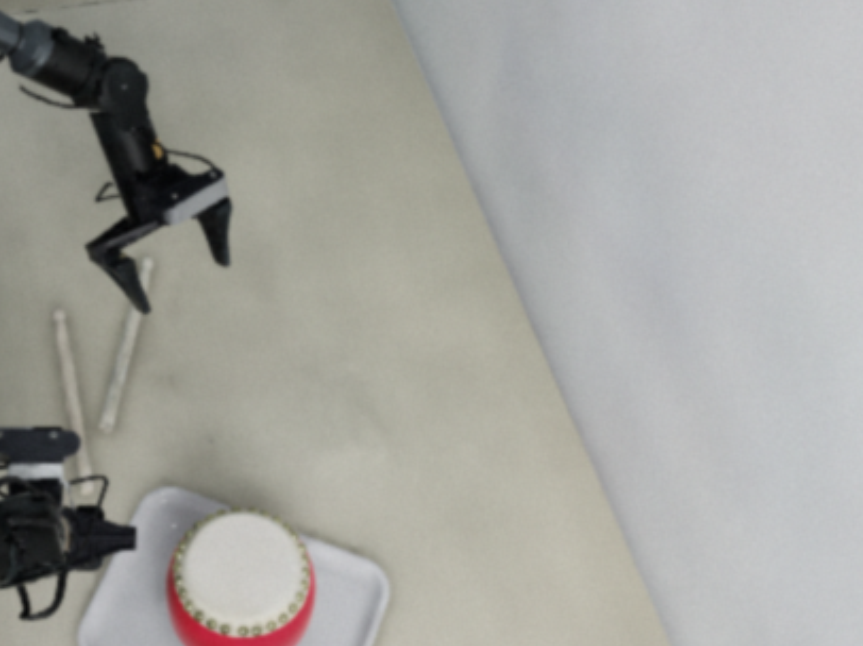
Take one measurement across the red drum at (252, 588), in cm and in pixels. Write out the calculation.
Physical size ≈ 13.6 cm
Endpoints: (166, 593), (316, 585)
Size in pixels = √((316 − 166)² + (593 − 585)²) = 150 px
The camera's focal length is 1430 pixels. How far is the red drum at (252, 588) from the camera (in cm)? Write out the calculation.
Distance from the camera = focal length × physical size ÷ size in pixels = 1430 × 13.6 ÷ 150 = 129.7 cm
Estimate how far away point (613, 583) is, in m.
1.40
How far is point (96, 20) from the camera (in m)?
1.89
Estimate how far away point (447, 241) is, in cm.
167.1
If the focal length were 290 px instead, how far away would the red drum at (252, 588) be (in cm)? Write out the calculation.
Distance from the camera = focal length × physical size ÷ size in pixels = 290 × 13.6 ÷ 150 = 26.3 cm
